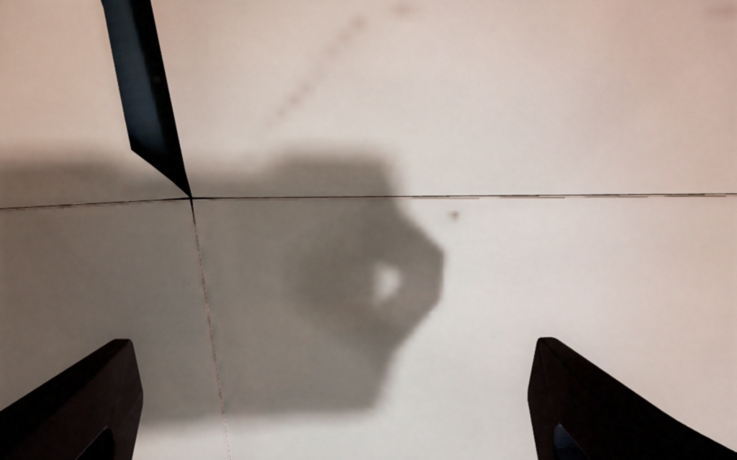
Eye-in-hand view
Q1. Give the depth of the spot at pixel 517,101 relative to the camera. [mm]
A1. 121 mm

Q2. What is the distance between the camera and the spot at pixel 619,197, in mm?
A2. 136 mm

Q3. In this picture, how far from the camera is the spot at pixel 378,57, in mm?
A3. 115 mm

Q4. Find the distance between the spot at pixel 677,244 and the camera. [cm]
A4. 14.1 cm

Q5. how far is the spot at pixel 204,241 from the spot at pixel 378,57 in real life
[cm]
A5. 5.4 cm

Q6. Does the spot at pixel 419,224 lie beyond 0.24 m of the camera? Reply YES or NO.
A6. NO

